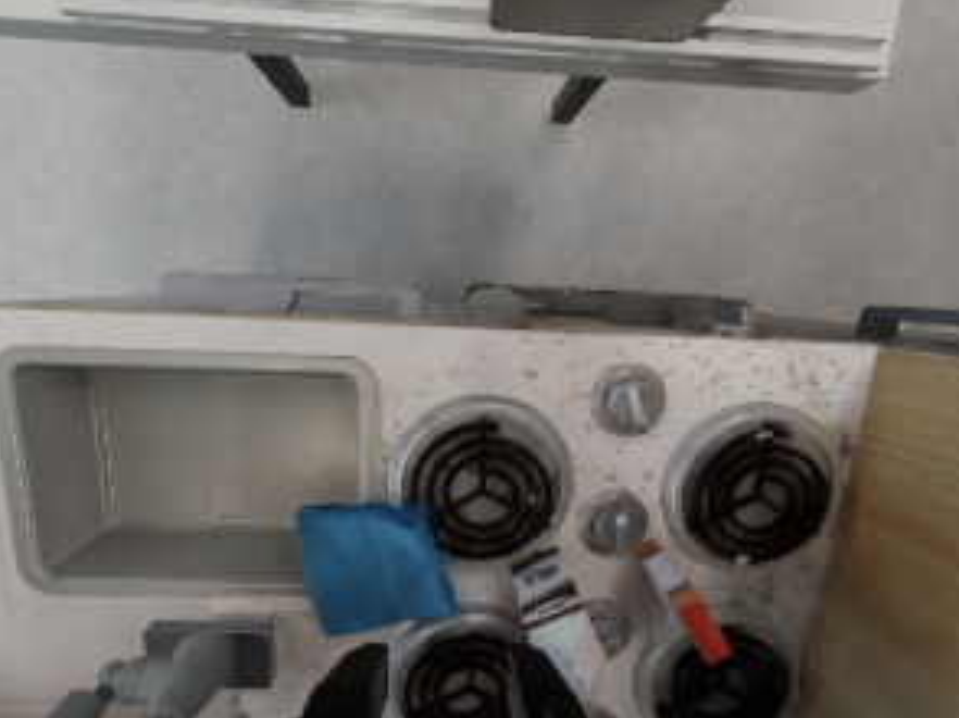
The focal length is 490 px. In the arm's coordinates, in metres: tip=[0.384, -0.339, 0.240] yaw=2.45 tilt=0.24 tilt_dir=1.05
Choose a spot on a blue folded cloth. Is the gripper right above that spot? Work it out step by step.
Blue folded cloth: pixel (353, 579)
Spot straight below the gripper: (443, 488)
Error right in the image ≈ -0.066 m
Error up in the image ≈ -0.073 m
Image right, in the arm's axes = (cos(yaw), sin(yaw)) = (cos(2.45), sin(2.45)) = (-0.770, 0.638)
Image up, in the arm's axes = (-sin(yaw), cos(yaw)) = (-0.638, -0.770)
Move = error right × image right + error up × image up = -0.066 × (-0.770, 0.638) + (-0.073) × (-0.638, -0.770) = (0.097, 0.014) m
Goal = tip + move = (0.384, -0.339) + (0.097, 0.014) = (0.481, -0.325) m
Length of the move = √(0.097² + 0.014²) = 0.098 m
Lined up (within 0.02 m)? 0.098 ≥ 0.02, so no
